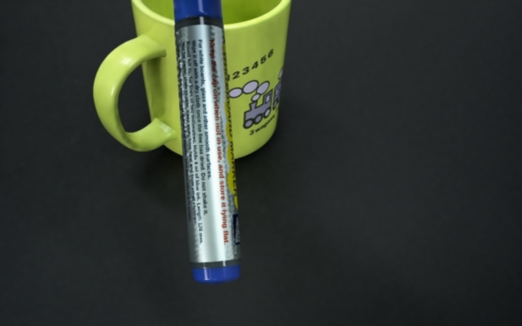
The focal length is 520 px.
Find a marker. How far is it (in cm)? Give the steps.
Position in the image: (205, 92)
Opposite edges: (199, 16), (217, 283)
Size in the image = sqrt((217 - 199)^2 + (283 - 16)^2) = 268 px
Real size: about 9.2 cm
Depth = focal length * real size / size in the image = 520 * 9.2 / 268 = 17.9 cm
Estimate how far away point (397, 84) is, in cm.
37.8
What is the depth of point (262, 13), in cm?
31.5
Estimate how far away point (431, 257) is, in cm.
27.7
